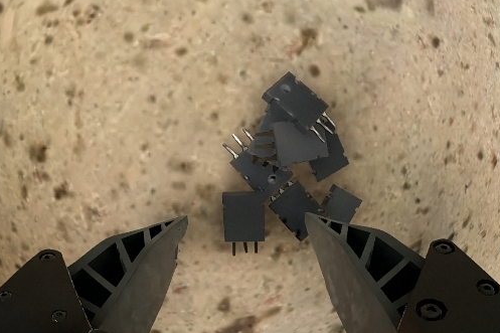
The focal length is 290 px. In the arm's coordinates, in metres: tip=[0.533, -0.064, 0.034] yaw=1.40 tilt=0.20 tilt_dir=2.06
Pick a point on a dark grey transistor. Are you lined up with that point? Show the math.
Dark grey transistor: pixel (252, 227)
Spot straight below the gripper: (242, 209)
Offset right in the picture ≈ 0.005 m
Offset up in the picture ≈ -0.010 m
Picture right, in the arm's axes = (cos(yaw), sin(yaw)) = (cos(1.40), sin(1.40)) = (0.170, 0.985)
Picture up, in the arm's axes = (-sin(yaw), cos(yaw)) = (-0.985, 0.170)
Move = offset right × picture right + offset up × picture up = 0.005 × (0.170, 0.985) + (-0.010) × (-0.985, 0.170) = (0.011, 0.003) m
New position = tip + move = (0.533, -0.064) + (0.011, 0.003) = (0.544, -0.061) m
Distance to move = √(0.011² + 0.003²) = 0.011 m
Lined up (within 0.02 m)? 0.011 < 0.02, so yes
